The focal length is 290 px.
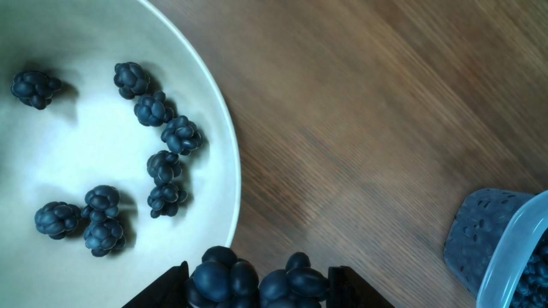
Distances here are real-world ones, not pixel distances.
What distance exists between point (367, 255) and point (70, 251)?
0.21 metres

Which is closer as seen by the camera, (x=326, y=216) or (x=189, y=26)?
(x=189, y=26)

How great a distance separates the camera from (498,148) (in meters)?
0.23

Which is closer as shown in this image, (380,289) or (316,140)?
(316,140)

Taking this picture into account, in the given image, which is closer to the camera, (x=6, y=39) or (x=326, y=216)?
(x=6, y=39)

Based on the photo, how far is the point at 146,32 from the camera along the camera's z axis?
14.1 centimetres

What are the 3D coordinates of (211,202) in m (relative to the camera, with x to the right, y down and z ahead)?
(-0.036, 0.028, 0.168)

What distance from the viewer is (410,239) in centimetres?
24.1

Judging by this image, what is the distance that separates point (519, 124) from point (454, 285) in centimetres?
14.3

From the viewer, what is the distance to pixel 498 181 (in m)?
0.24

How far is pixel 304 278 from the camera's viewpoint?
0.07m

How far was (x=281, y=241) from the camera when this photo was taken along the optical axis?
0.770 ft

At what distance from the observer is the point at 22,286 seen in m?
0.15

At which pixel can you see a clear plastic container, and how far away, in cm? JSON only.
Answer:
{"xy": [504, 248], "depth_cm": 17.2}

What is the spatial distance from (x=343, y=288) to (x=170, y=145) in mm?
119

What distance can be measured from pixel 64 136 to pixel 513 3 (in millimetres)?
320

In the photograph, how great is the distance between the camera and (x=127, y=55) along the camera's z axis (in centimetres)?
16.5

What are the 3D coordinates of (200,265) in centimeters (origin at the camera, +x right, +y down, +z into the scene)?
(-1.9, 2.9, 7.6)
